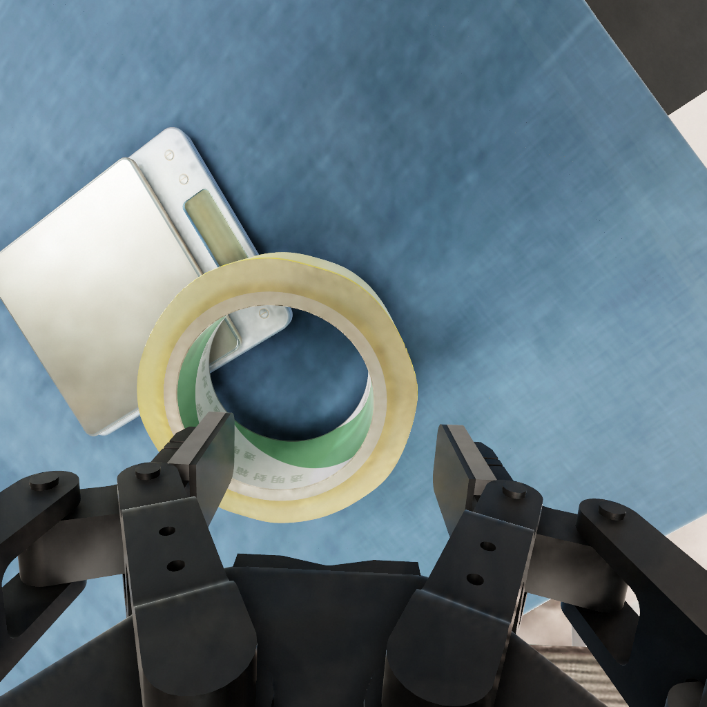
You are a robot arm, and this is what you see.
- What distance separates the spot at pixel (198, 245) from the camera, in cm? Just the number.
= 22.9
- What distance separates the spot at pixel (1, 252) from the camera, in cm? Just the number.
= 23.8
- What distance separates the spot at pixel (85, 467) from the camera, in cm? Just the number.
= 27.2
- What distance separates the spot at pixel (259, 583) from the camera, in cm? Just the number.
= 7.6
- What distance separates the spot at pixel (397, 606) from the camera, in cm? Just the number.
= 7.3
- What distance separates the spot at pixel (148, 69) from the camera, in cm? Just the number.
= 22.8
